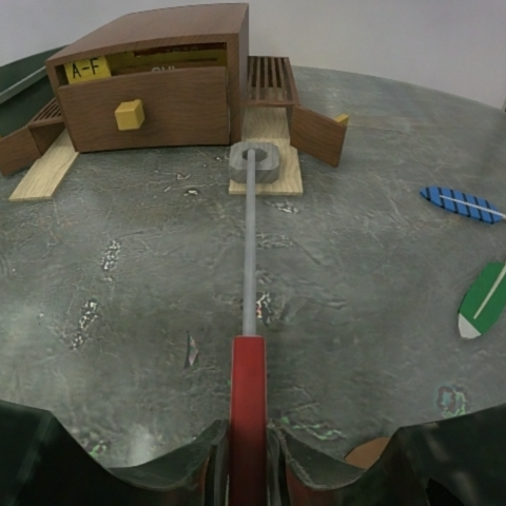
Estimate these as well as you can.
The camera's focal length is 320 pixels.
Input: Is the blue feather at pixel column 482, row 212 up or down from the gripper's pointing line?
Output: up
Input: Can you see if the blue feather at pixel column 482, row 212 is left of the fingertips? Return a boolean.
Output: false
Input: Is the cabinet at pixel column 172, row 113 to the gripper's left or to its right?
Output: left
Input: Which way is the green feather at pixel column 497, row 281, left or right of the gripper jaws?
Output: right
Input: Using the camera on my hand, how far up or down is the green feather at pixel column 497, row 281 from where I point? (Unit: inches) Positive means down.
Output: -0.1
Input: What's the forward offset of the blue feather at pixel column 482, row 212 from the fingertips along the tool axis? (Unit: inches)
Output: 6.3
